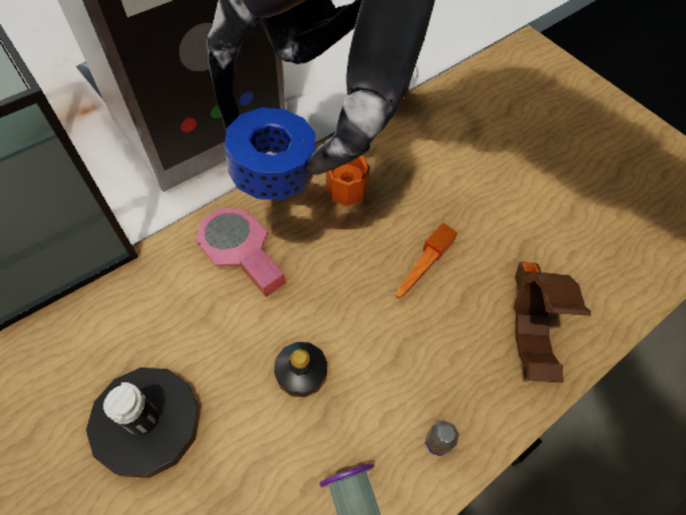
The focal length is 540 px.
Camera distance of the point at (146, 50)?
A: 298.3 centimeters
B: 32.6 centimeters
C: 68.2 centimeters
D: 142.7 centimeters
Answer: B
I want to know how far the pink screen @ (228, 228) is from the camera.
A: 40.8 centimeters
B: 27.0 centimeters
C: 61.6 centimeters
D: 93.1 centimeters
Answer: A
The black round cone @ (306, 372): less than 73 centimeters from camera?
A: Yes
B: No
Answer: A
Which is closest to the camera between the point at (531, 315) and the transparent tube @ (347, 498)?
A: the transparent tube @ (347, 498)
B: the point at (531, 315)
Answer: A
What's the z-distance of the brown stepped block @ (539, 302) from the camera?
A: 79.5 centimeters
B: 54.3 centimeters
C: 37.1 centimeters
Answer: C
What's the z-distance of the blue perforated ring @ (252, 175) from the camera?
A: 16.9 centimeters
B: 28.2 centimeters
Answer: B
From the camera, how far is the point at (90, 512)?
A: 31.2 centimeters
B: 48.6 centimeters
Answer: A
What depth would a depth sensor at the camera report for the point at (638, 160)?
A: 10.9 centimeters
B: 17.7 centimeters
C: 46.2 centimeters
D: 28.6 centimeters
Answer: C
